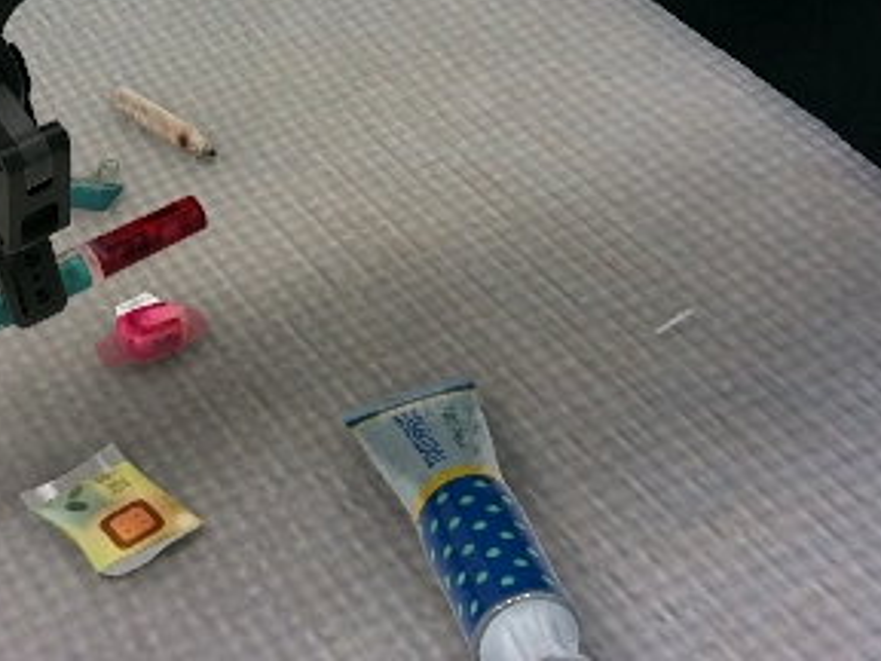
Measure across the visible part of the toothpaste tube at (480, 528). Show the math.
Physical size ~ 3.6 cm
Edges: (425, 554), (522, 509)
Apparent size = sqrt((522 - 425)**2 + (554 - 509)**2) = 107 px
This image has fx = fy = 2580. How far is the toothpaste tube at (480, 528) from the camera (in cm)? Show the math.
Distance = focal length * physical size / apparent size = 2580 * 3.6 / 107 = 86.8 cm
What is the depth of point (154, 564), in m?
0.937
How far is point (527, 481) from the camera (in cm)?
93.9
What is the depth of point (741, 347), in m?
0.984
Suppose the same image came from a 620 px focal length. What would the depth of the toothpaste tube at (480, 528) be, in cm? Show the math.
Distance = focal length * physical size / apparent size = 620 * 3.6 / 107 = 20.9 cm
